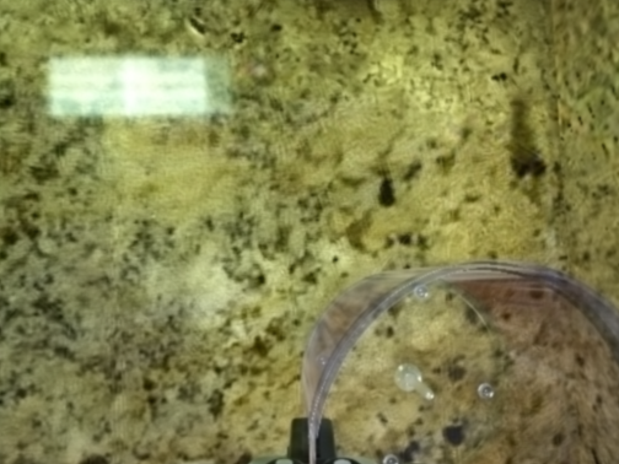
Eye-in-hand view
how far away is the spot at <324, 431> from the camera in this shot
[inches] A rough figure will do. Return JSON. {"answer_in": 6}
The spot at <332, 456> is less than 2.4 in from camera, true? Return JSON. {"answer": false}
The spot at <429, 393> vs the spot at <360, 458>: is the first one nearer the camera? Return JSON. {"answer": false}
